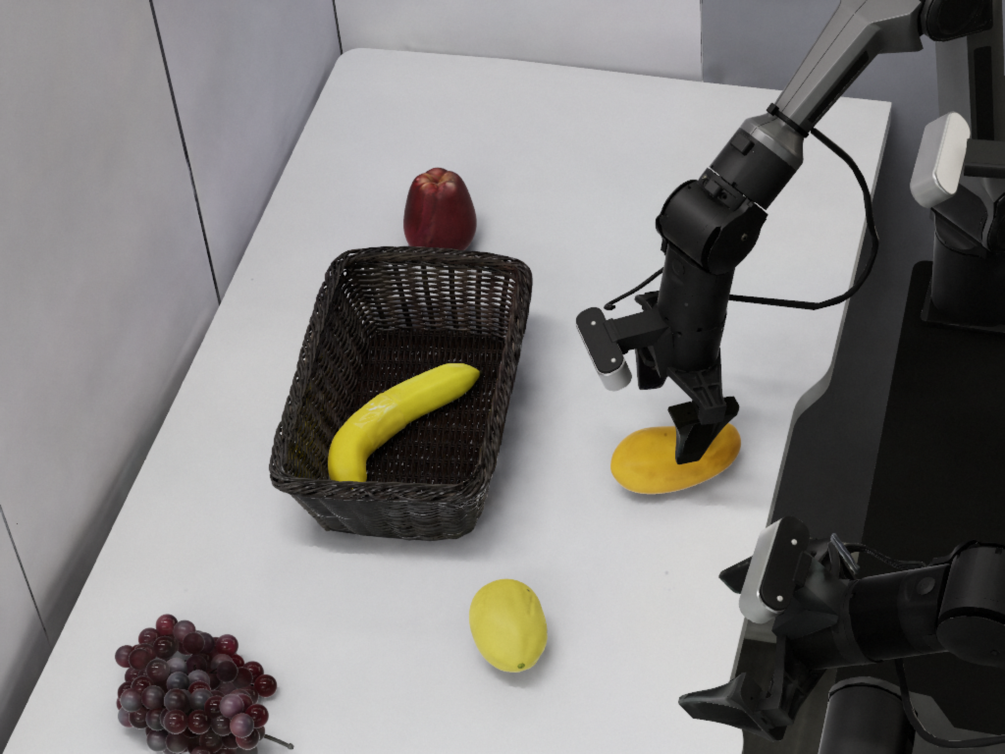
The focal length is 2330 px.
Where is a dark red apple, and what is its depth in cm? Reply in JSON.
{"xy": [430, 199], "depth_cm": 221.4}
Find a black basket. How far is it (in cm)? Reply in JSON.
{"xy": [458, 509], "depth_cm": 197.2}
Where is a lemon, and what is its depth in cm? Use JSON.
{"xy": [493, 627], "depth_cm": 188.7}
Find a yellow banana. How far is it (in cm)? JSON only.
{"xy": [344, 449], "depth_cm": 203.5}
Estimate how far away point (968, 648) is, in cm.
149.1
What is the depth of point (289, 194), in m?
2.35
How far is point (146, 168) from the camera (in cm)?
204.6
